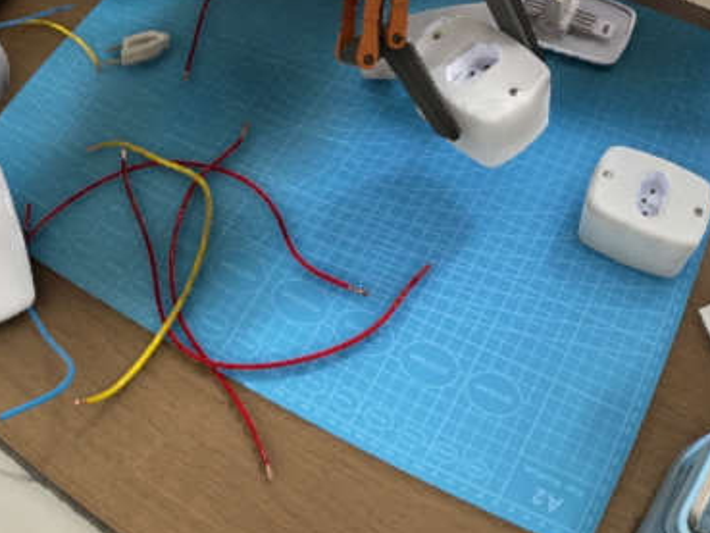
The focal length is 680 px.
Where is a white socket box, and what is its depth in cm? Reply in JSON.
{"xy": [503, 89], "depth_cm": 36.9}
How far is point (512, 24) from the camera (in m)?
0.375
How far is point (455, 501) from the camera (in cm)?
38.9
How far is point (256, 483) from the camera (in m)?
0.398
